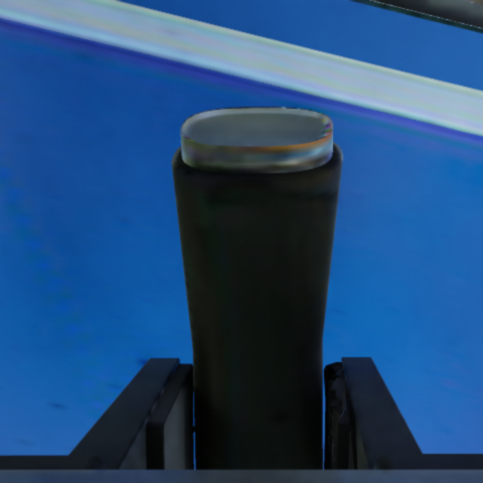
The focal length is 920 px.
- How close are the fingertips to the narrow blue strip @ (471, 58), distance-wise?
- About 11.2 cm.
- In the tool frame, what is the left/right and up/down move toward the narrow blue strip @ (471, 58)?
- 5.4 cm right, 8.3 cm up.
